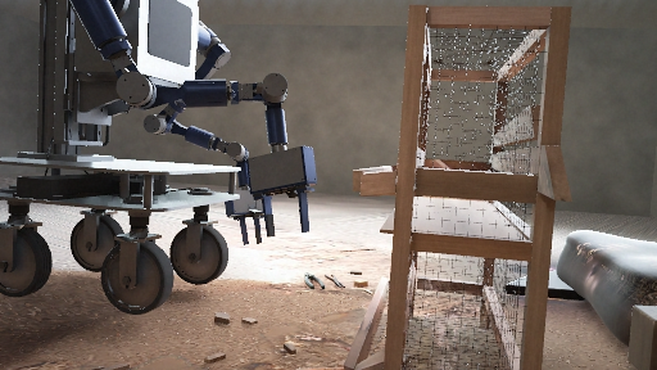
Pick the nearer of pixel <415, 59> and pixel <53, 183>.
pixel <415, 59>
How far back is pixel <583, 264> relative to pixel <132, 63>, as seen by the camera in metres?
0.62
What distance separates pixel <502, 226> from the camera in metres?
0.92
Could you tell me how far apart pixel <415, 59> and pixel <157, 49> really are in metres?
0.81
